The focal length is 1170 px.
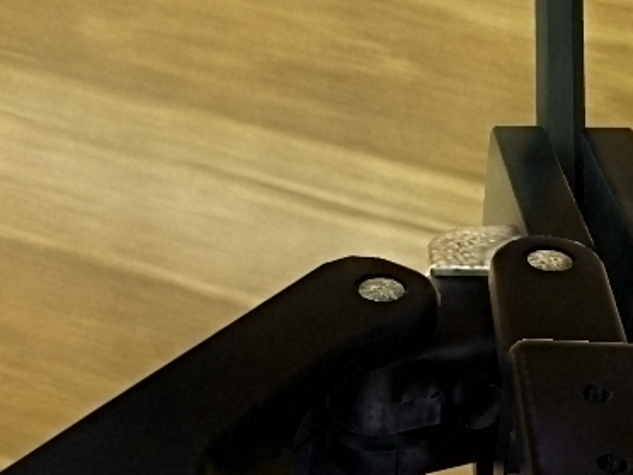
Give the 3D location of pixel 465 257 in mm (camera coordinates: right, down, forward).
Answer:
(17, 2, 137)

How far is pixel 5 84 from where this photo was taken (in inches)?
11.22

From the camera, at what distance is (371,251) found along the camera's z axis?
0.874 ft

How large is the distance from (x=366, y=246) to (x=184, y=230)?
4.4 centimetres

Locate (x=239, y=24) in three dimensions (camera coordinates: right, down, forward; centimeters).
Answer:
(-1.8, -4.9, 27.2)

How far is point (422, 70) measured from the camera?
10.34 inches

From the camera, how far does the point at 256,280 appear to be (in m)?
0.272

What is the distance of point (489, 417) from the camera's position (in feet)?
0.417

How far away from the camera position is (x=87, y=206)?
0.923 feet

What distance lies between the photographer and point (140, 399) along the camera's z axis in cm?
10.1

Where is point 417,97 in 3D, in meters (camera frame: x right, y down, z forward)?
(0.022, -0.031, 0.263)

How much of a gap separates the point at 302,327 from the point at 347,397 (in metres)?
0.014

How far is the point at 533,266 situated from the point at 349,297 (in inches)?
0.79

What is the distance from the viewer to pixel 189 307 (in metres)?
0.276

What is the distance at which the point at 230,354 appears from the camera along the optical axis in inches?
4.20
